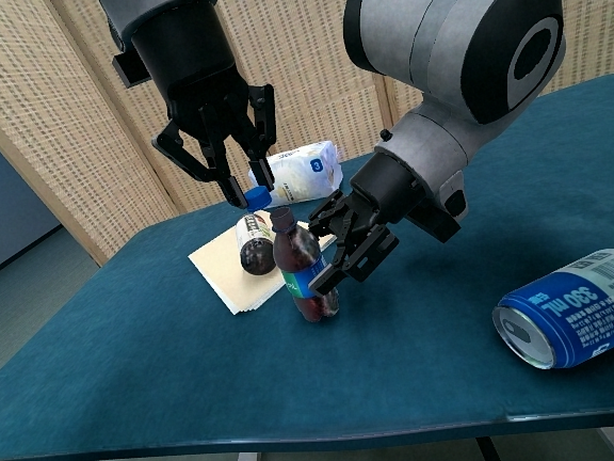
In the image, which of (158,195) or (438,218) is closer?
(438,218)

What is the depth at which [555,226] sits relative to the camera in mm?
390

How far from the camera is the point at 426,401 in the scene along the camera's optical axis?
26.4 cm

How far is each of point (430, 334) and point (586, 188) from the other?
325 millimetres

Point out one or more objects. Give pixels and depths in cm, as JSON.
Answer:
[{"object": "dark brown bottle", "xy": [251, 224], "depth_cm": 52.5}, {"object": "small soda bottle", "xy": [300, 259], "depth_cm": 31.9}]

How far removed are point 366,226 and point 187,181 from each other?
1.13 m

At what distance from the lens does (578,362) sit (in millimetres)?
233

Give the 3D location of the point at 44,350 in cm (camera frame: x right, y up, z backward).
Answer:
(-52.4, -23.9, -52.6)

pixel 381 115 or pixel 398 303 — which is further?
pixel 381 115

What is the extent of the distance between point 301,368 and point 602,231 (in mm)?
382

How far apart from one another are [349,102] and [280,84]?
26.5 cm

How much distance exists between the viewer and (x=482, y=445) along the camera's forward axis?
0.39 meters

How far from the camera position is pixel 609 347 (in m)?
0.24

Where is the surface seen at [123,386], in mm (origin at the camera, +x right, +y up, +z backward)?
(-262, -222, -385)

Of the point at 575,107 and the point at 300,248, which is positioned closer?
the point at 300,248

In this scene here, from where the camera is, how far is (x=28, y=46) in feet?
2.58

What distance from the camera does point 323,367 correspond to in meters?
0.32

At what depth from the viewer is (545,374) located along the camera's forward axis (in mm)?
258
